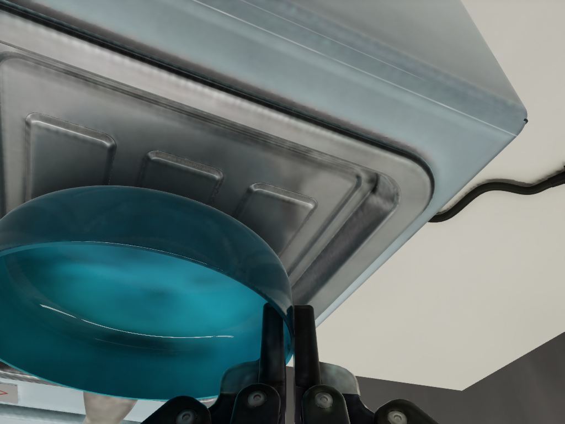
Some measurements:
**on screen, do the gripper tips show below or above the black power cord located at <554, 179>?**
Below

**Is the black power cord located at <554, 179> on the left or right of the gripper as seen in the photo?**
Right

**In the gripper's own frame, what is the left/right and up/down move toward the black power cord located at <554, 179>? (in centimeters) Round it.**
Right: 25 centimeters; down: 5 centimeters

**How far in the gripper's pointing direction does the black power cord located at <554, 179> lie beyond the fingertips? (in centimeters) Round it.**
25 centimeters

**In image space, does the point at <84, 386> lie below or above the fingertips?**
Below

